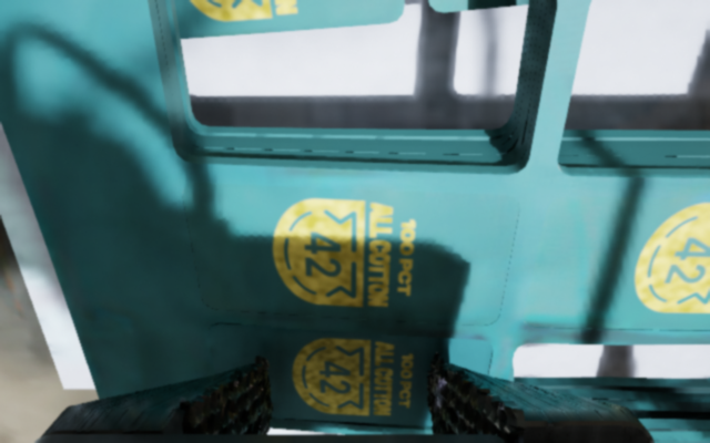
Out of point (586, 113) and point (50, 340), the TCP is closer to point (586, 113).
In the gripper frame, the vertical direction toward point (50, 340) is down.
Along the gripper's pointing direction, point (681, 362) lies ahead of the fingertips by 7.8 centimetres.
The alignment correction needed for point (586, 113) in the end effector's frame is 7.6 centimetres right and 7.5 centimetres up.
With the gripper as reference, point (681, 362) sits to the right.
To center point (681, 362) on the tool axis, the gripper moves 14.3 centimetres right and 3.3 centimetres down.
